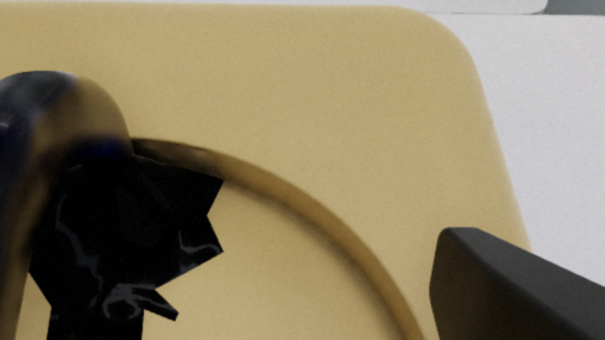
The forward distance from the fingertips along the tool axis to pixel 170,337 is 23 millimeters.
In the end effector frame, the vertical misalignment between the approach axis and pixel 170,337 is 30 millimeters down.
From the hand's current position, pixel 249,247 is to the right.
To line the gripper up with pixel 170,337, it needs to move 6 millimeters to the right.
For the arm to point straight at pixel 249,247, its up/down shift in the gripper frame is 20 millimeters down.
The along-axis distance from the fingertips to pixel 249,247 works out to 39 millimeters.
